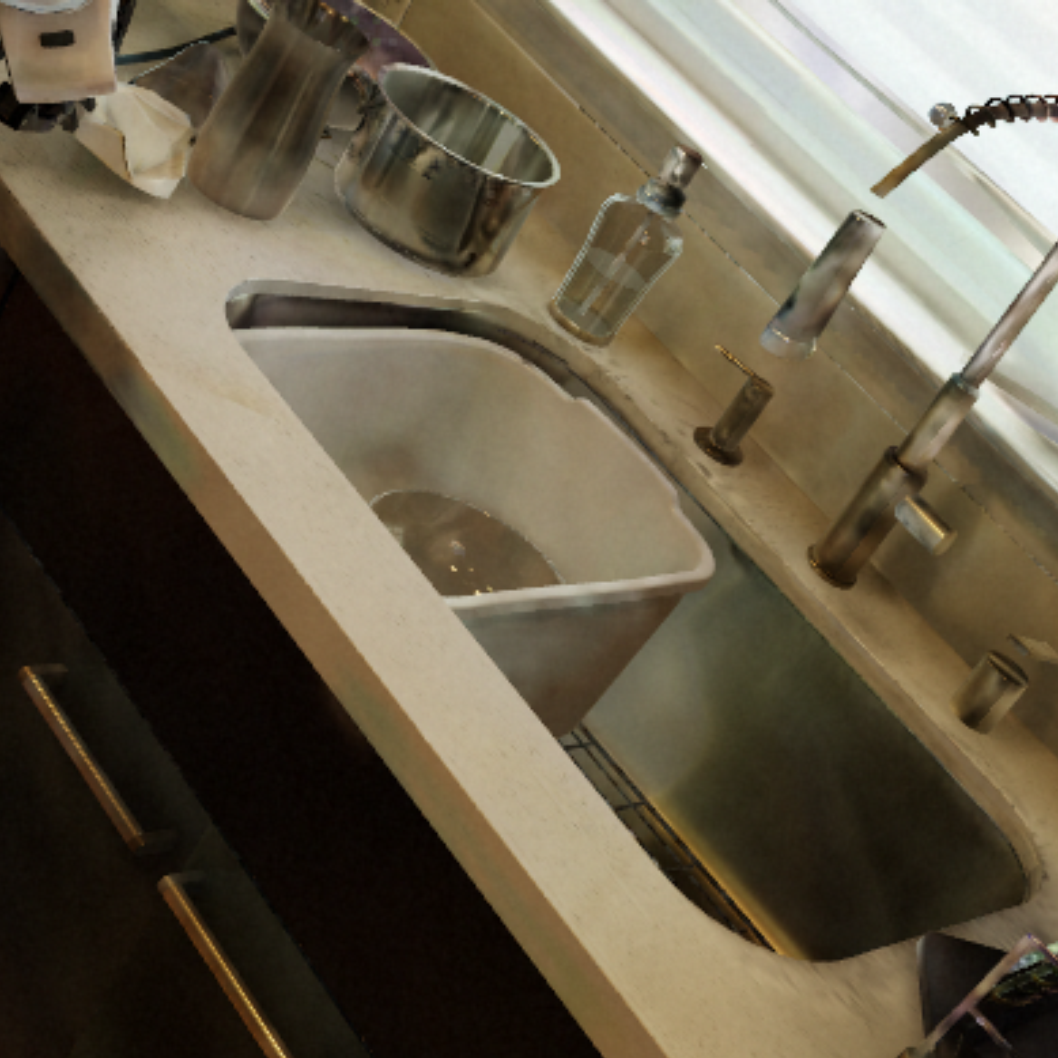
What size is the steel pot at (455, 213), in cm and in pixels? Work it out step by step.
Physical size: about 15.8 cm
Edge pixels: (362, 121), (521, 227)
Size in the image = sqrt((521 - 362)^2 + (227 - 121)^2) = 191 px
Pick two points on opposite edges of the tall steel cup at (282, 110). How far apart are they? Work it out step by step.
Physical size: about 7.8 cm
Edge pixels: (228, 83), (323, 130)
Size in the image = sqrt((323 - 228)^2 + (130 - 83)^2) = 106 px
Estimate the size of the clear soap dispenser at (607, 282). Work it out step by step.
Physical size: about 13.1 cm
Edge pixels: (574, 337), (652, 212)
Size in the image = sqrt((652 - 574)^2 + (337 - 212)^2) = 147 px
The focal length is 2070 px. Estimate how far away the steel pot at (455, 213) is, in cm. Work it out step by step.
Distance = focal length * physical size / size in the image = 2070 * 15.8 / 191 = 171.2 cm
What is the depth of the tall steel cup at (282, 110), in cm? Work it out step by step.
Distance = focal length * physical size / size in the image = 2070 * 7.8 / 106 = 152.3 cm
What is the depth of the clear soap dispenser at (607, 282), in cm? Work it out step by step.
Distance = focal length * physical size / size in the image = 2070 * 13.1 / 147 = 184.5 cm
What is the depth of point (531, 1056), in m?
1.18
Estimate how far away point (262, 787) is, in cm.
132.3
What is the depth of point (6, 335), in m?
1.49
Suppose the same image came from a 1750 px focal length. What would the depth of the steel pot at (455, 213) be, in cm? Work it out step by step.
Distance = focal length * physical size / size in the image = 1750 * 15.8 / 191 = 144.8 cm
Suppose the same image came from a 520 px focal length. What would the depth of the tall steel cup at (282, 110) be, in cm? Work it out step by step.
Distance = focal length * physical size / size in the image = 520 * 7.8 / 106 = 38.3 cm
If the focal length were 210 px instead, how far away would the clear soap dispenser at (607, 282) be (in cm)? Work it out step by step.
Distance = focal length * physical size / size in the image = 210 * 13.1 / 147 = 18.7 cm
